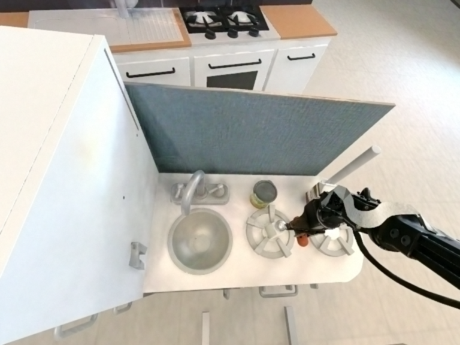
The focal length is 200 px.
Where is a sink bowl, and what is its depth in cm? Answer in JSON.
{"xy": [190, 249], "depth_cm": 54.7}
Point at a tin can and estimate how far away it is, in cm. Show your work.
Position in the image: (265, 196)
Opposite edges: (252, 204), (273, 183)
Size in pixels = sqrt((273 - 252)^2 + (204 - 183)^2) = 30 px
True size: about 8.2 cm
Distance = focal length * true size / size in pixels = 200 * 8.2 / 30 = 54.7 cm
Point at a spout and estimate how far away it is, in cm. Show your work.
Position in the image: (197, 182)
Opposite edges: (182, 214), (203, 172)
Size in pixels = sqrt((203 - 182)^2 + (214 - 172)^2) = 47 px
True size: about 10.0 cm
Distance = focal length * true size / size in pixels = 200 * 10.0 / 47 = 42.6 cm
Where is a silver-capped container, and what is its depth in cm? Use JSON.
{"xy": [278, 230], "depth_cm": 46.8}
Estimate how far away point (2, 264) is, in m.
0.133
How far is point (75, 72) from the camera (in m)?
0.219
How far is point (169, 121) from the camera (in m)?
0.396
